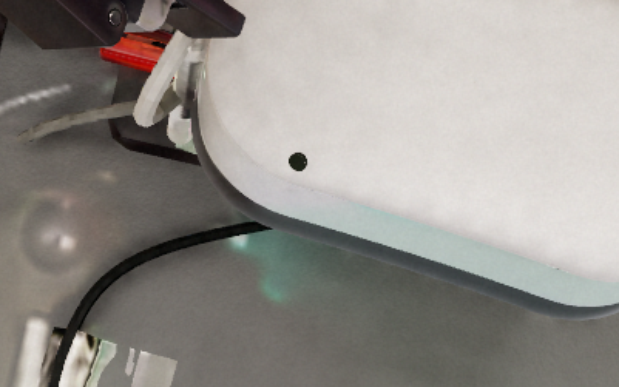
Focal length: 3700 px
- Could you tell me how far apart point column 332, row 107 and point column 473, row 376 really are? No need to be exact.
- ~0.2 metres
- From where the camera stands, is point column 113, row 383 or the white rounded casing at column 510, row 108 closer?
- the white rounded casing at column 510, row 108
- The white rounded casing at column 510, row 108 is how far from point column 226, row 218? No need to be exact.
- ~0.2 metres
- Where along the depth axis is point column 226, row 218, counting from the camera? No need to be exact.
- ~1.3 metres
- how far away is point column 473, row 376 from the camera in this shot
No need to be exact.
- ~1.3 metres
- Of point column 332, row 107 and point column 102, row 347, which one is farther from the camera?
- point column 102, row 347
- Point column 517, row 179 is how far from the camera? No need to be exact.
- ~1.1 metres
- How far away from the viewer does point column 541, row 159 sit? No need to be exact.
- ~1.1 metres
